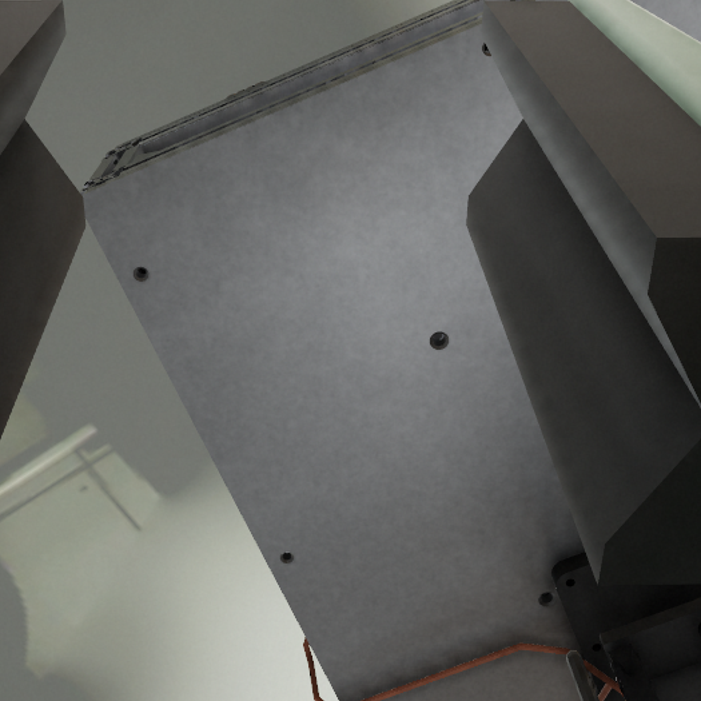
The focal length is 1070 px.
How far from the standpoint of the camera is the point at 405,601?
2.545 feet

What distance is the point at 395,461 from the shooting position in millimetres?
730

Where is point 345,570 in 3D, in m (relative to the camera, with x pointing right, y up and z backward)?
(-0.004, -0.155, -0.763)

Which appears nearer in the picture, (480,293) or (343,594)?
(480,293)

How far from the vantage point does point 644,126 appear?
0.06 metres

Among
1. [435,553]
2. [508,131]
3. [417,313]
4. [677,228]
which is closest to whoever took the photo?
[677,228]

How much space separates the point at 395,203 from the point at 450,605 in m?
0.30

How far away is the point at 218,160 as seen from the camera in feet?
2.11

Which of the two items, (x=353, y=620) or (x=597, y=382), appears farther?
(x=353, y=620)

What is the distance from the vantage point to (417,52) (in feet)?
2.04

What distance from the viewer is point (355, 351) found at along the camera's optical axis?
697mm

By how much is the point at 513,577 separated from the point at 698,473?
0.74 m

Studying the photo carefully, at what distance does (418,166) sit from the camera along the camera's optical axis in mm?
650

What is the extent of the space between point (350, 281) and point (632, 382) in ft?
2.02

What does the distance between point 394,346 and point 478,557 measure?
174 millimetres

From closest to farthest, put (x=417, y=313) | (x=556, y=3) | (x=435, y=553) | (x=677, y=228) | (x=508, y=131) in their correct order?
(x=677, y=228), (x=556, y=3), (x=508, y=131), (x=417, y=313), (x=435, y=553)

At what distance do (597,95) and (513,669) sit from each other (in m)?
0.78

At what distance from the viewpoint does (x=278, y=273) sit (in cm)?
67.3

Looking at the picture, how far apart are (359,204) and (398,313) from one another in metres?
0.08

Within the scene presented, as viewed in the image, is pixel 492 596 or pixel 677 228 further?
pixel 492 596

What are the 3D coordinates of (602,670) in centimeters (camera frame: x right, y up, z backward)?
(18.2, -23.1, -79.0)

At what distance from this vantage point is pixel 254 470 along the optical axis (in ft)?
2.39

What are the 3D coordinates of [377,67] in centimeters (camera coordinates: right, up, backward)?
(1.6, 16.8, -62.9)
